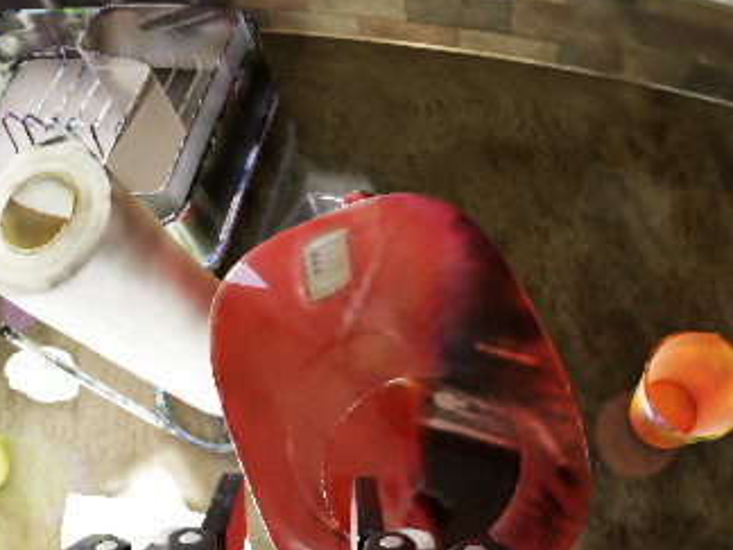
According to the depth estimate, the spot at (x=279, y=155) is 25 in from the camera.
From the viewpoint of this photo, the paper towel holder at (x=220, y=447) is 21 in away.
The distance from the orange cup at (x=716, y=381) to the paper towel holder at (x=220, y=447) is 15 in.
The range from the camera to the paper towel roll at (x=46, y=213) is 13 in.
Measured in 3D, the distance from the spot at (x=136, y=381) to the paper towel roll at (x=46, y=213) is 11 in.
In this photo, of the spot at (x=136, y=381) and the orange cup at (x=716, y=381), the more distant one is the spot at (x=136, y=381).
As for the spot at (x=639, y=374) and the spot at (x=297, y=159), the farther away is the spot at (x=297, y=159).
